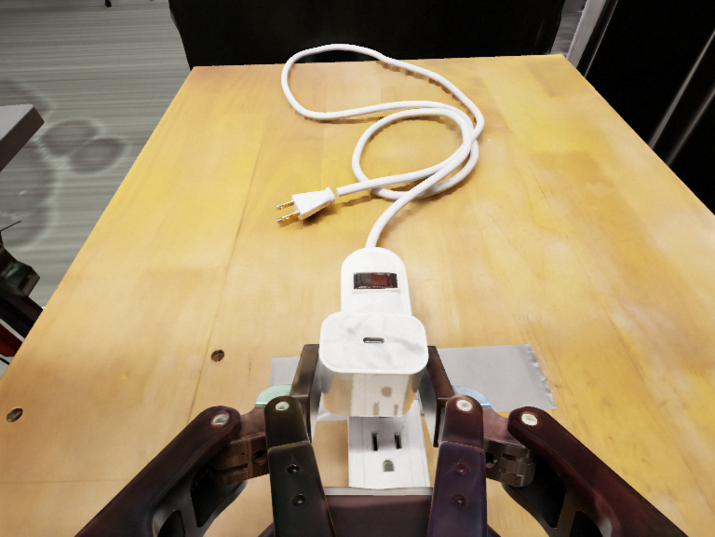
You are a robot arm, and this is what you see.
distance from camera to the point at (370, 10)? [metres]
0.589 metres.
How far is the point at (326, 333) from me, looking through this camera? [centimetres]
14.9 centimetres.
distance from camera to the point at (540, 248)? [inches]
13.2 inches.
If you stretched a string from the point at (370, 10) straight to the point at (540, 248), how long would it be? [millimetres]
482 millimetres.
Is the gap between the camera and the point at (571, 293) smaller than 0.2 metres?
No.
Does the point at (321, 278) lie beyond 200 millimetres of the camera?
Yes.
